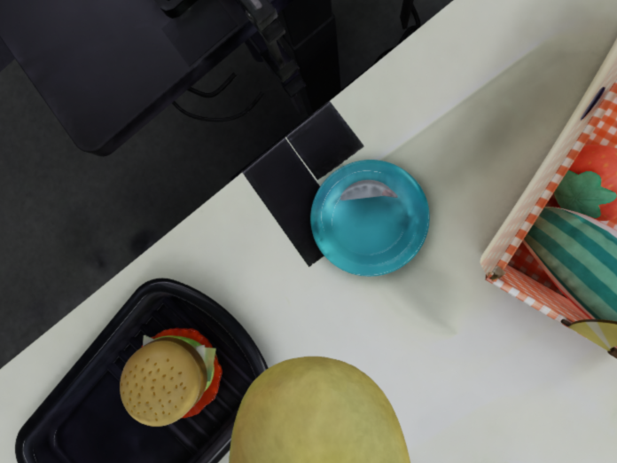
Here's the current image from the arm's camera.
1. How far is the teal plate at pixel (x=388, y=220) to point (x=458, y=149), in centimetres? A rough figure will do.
8 cm or so.
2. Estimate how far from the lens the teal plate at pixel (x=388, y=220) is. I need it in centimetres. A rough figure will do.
I'd say 33 cm.
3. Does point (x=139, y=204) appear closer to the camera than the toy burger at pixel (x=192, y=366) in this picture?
no
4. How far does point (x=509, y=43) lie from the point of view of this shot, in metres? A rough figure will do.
Estimated at 0.33 m.
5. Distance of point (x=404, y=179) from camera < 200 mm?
no
